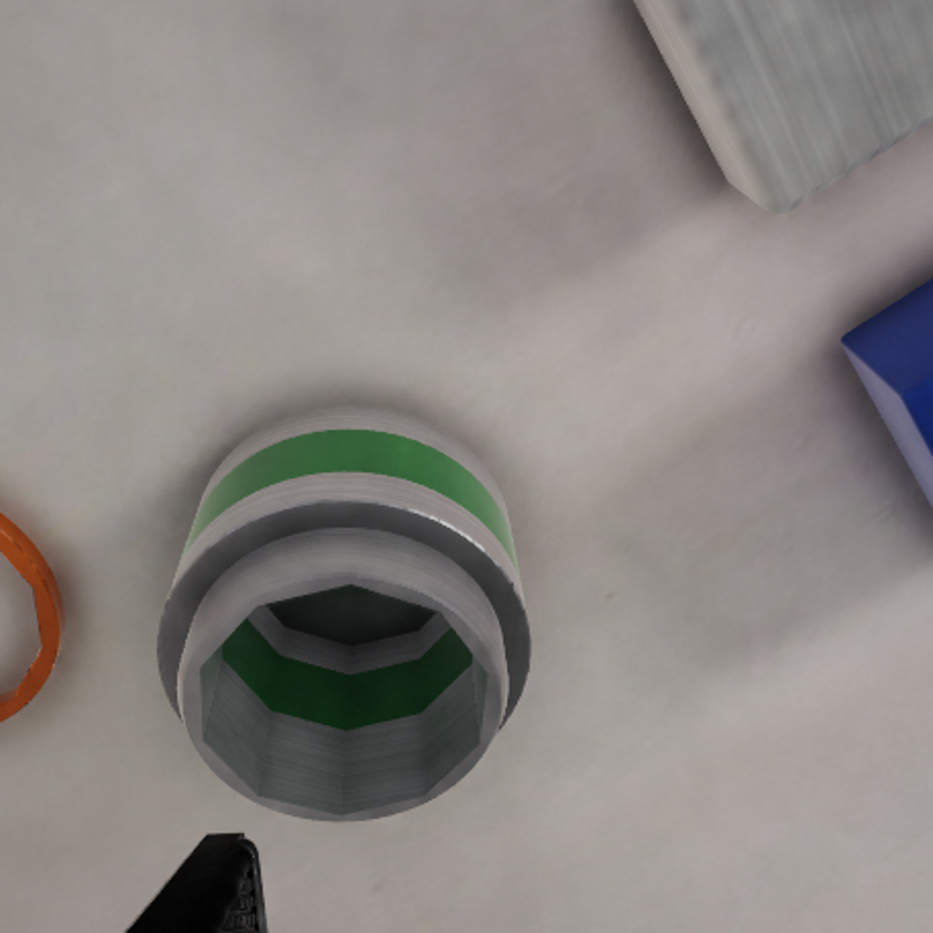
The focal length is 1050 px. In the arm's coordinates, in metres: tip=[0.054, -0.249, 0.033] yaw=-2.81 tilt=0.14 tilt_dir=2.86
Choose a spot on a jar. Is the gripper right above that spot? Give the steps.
Jar: pixel (326, 697)
Spot straight below the gripper: (526, 533)
Gap right in the image ≈ -0.034 m
Gap up in the image ≈ -0.017 m
Image right, in the arm's axes = (cos(yaw), sin(yaw)) = (cos(-2.81), sin(-2.81)) = (-0.946, -0.326)
Image up, in the arm's axes = (-sin(yaw), cos(yaw)) = (0.326, -0.946)
Move = gap right × image right + gap up × image up = -0.034 × (-0.946, -0.326) + (-0.017) × (0.326, -0.946) = (0.027, 0.027) m
Target = tip + move = (0.054, -0.249) + (0.027, 0.027) = (0.081, -0.222) m
Length of the move = √(0.027² + 0.027²) = 0.038 m
Lined up (within 0.02 m)? 0.038 ≥ 0.02, so no
